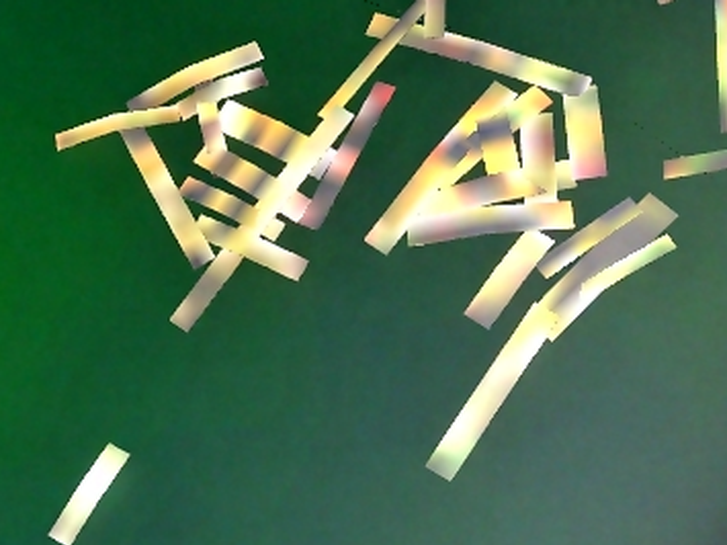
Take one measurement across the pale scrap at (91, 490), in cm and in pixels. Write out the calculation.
Real span ≈ 1.2 cm
Endpoints: (58, 540), (119, 448)
Span in the image = √((119 - 58)² + (540 - 448)²) = 110 px
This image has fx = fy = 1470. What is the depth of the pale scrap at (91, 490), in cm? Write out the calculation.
Depth = focal length × real span / span in the image = 1470 × 1.2 / 110 = 16.0 cm
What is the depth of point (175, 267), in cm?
16.7
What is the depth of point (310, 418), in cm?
15.9
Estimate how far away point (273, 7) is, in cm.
17.9
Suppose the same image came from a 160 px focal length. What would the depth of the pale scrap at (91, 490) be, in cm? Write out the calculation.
Depth = focal length × real span / span in the image = 160 × 1.2 / 110 = 1.7 cm
